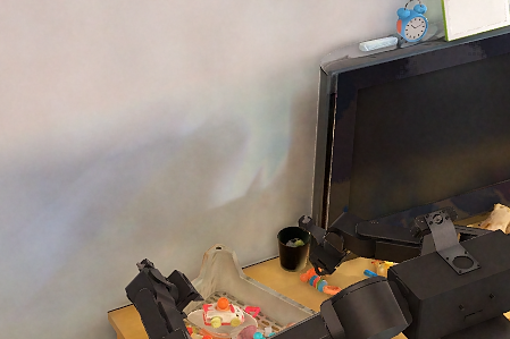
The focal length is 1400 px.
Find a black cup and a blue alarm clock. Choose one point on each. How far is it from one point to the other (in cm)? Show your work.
Black cup: at (286, 257), depth ≈ 342.0 cm
Blue alarm clock: at (414, 18), depth ≈ 316.6 cm
Difference across the image ≈ 61.3 cm
Depth difference = 342.0 - 316.6 = 25.4 cm
Distance = √(difference across the image² + depth difference²) = √(61.3² + 25.4²) = 66.4 cm
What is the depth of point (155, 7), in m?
2.867
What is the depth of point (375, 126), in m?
3.244
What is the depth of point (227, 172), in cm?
324.2
